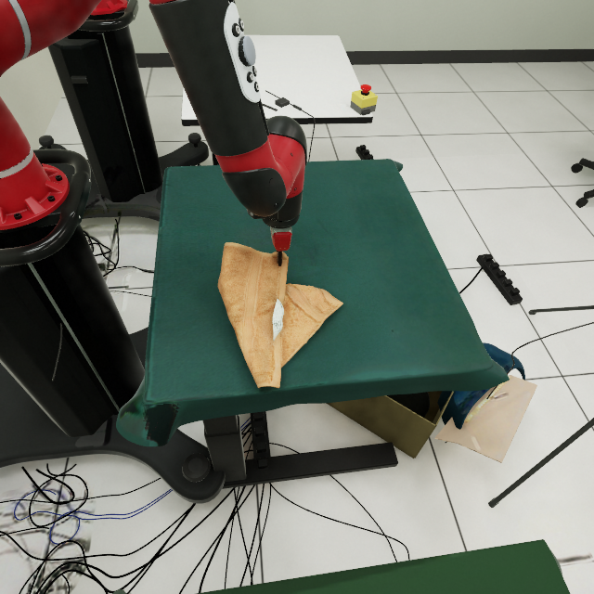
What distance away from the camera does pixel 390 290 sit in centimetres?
100.2

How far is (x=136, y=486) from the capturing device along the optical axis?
1392 mm

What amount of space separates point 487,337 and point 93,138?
1.847m

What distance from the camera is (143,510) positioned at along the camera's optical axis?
1.345m

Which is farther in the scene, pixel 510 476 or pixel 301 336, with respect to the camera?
pixel 510 476

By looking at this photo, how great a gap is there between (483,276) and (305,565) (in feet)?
4.796

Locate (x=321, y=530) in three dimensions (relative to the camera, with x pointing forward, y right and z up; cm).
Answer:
(133.2, 7.5, -70.9)

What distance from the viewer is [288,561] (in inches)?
50.18

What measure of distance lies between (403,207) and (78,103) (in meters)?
1.363

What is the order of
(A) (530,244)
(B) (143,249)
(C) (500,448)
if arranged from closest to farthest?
1. (C) (500,448)
2. (B) (143,249)
3. (A) (530,244)

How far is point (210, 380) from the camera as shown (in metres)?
0.832

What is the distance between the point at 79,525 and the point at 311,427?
77.3 centimetres

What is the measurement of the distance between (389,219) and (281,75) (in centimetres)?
91.4

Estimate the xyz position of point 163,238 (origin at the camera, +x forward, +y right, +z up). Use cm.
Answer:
(108.5, -33.0, 14.6)

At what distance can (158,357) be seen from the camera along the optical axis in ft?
2.824

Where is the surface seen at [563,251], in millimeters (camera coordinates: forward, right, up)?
(2211, 1345, 232)

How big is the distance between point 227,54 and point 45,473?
143.0 centimetres

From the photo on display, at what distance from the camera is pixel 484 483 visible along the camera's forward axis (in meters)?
1.445

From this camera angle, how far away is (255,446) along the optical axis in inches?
57.29

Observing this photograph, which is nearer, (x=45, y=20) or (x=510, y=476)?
(x=45, y=20)

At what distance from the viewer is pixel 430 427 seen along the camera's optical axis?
1310 mm

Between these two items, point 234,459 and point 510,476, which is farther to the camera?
point 510,476

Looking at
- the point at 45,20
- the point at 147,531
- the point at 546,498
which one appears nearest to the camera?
the point at 45,20
